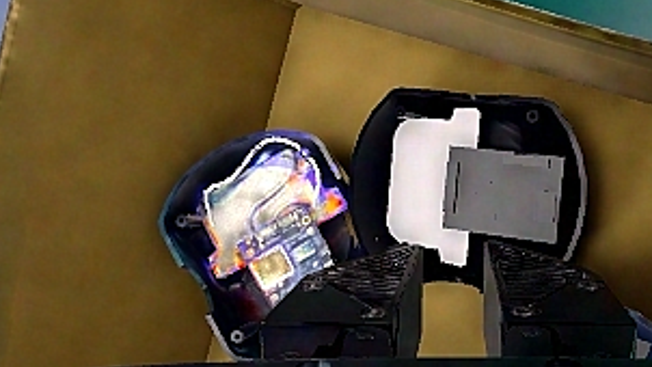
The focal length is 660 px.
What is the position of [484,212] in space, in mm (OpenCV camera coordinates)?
(74, 14, 296)

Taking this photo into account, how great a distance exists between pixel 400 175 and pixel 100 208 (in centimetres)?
13.6

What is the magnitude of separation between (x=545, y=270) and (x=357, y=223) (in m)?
0.17

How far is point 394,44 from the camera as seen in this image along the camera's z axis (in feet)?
1.15

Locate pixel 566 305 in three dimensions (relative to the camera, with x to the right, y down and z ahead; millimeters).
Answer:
(47, 24, 122)

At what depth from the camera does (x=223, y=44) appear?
34.5 cm

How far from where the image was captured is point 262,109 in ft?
1.26

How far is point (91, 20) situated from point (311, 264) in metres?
0.15

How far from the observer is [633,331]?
10.6cm

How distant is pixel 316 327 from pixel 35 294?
0.23m

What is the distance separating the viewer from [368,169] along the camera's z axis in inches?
12.72

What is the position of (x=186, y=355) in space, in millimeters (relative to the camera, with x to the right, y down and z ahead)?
(-75, 98, 402)

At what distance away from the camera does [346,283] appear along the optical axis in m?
0.15

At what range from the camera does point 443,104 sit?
32.2 centimetres

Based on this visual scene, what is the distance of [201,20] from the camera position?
13.00 inches

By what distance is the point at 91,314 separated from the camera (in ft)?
1.10

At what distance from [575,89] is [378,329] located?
226mm
